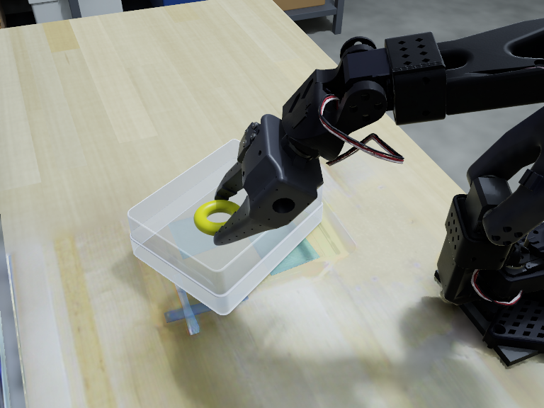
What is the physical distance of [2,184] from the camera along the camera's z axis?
1.893ft

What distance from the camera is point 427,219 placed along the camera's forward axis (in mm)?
549

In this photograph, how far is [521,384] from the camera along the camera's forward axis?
416 mm

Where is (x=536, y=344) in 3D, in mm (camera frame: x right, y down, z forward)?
(206, 109, 426)

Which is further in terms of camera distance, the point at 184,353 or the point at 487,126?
the point at 487,126

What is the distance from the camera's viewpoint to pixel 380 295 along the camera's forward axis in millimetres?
477

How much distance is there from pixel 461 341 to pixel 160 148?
0.38 metres

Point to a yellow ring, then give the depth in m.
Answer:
[212,228], 0.411 m

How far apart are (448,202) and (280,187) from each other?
290 mm

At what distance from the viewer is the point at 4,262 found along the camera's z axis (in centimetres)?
48.1

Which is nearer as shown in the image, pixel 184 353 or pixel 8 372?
pixel 8 372

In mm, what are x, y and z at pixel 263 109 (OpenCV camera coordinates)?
(-10, -120, 693)

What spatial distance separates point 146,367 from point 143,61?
494 millimetres

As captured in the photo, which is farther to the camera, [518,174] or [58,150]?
[518,174]

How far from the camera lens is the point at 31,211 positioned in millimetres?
547

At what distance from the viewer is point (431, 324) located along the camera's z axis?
17.92 inches

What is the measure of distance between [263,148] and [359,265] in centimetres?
19.7

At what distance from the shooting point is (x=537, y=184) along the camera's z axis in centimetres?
34.0
